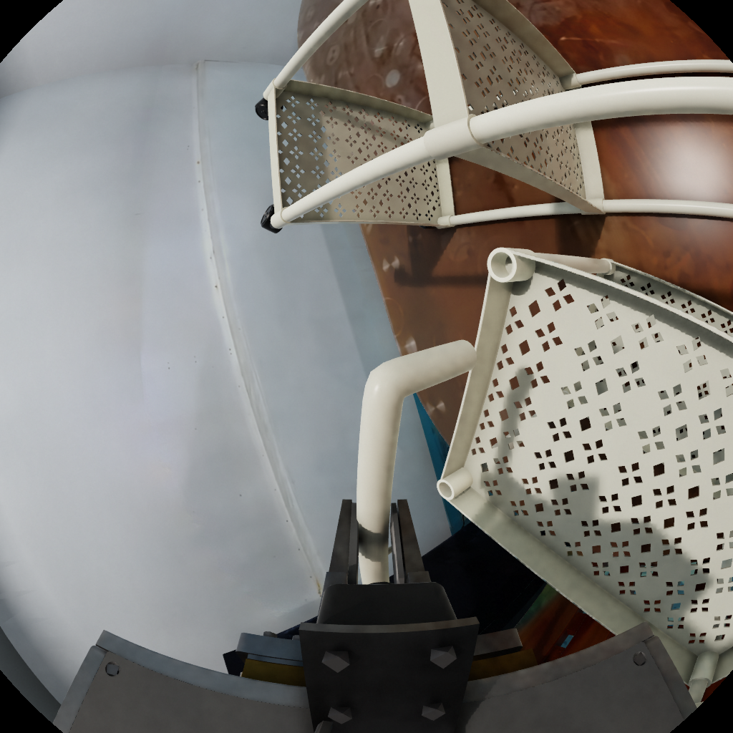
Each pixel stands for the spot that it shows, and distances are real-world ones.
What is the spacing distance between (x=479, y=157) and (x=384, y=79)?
58.8 cm

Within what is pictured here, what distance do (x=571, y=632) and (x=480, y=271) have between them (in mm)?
589

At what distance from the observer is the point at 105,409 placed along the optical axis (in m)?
1.046

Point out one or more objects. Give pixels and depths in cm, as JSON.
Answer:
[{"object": "white handle", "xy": [374, 498], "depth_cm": 11.5}]

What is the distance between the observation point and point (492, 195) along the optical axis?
421 mm

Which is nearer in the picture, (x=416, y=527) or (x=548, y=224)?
(x=548, y=224)

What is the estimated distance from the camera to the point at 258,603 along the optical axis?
1.211 meters

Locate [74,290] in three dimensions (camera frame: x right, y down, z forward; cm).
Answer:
(-129.1, -33.3, 101.3)

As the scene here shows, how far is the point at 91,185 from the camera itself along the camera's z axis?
3.487 feet

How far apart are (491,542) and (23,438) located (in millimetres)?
2187

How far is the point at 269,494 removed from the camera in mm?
1359

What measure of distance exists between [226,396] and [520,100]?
141.0 cm

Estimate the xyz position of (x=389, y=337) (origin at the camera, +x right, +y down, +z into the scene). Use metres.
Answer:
(0.128, -0.159, 1.793)

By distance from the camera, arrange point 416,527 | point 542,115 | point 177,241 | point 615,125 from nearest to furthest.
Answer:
point 542,115, point 615,125, point 177,241, point 416,527

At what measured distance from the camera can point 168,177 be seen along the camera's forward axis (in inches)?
50.91

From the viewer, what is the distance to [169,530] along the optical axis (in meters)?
1.094

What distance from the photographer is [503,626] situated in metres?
0.803

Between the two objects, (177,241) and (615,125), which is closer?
(615,125)
